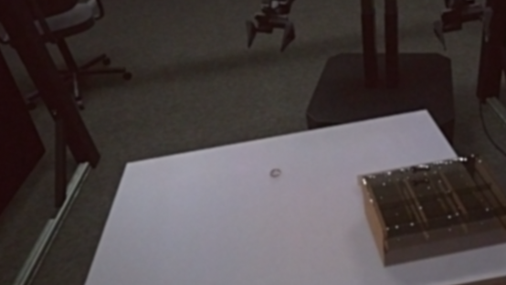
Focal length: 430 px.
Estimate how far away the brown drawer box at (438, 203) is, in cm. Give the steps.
True span ~ 16.6 cm
Edge pixels: (430, 162), (448, 254)
Span in pixels = sqrt((448 - 430)**2 + (254 - 162)**2) = 94 px
Distance from the camera = focal length * true span / span in pixels = 430 * 16.6 / 94 = 75.9 cm
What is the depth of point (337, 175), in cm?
98.5
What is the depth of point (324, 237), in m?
0.84
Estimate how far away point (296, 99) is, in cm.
239.4
